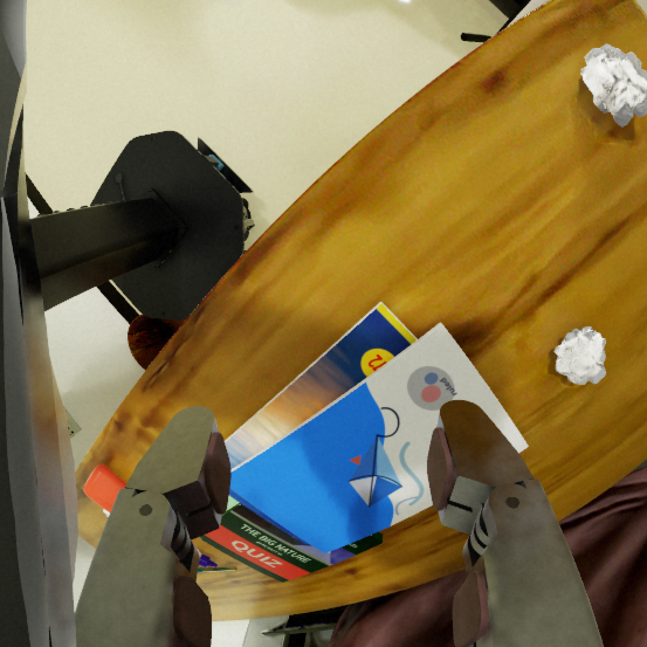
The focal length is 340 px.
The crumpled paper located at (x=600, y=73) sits 144 millimeters from the camera.
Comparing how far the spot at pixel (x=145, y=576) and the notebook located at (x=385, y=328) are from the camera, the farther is the notebook located at (x=385, y=328).
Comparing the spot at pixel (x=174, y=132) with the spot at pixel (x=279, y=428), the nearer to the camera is the spot at pixel (x=279, y=428).
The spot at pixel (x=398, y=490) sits 333 millimeters from the camera.
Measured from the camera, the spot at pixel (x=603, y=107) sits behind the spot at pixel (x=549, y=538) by 90 millimeters.
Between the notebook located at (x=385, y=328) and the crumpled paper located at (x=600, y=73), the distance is 281 millimeters.
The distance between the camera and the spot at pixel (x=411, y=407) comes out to 295 millimeters.
